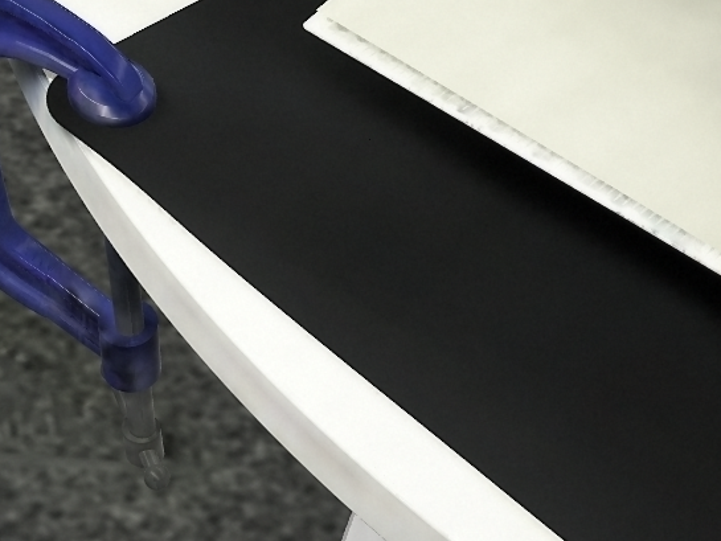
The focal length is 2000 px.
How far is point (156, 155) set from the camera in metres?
0.676

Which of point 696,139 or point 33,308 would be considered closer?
point 696,139

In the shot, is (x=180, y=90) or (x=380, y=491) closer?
(x=380, y=491)

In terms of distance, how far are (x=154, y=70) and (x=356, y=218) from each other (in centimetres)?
9.7

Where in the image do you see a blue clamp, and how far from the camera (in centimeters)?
[17, 17], 68.8 centimeters

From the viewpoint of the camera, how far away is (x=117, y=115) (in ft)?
2.234

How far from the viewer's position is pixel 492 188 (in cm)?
68.6

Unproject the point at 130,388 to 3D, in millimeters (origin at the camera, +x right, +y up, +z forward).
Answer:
(-91, -47, 791)

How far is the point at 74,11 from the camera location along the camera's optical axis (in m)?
0.726

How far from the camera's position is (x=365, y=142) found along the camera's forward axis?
69.4 centimetres

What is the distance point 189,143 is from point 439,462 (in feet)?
0.500

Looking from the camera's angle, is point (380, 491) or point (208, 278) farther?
point (208, 278)

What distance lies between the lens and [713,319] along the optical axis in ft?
2.153

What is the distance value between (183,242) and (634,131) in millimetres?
149

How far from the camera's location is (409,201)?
67.6cm

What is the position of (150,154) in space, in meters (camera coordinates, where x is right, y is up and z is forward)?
(-0.071, 0.039, 0.676)

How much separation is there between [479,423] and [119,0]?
0.227 metres

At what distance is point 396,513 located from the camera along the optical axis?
0.597 m
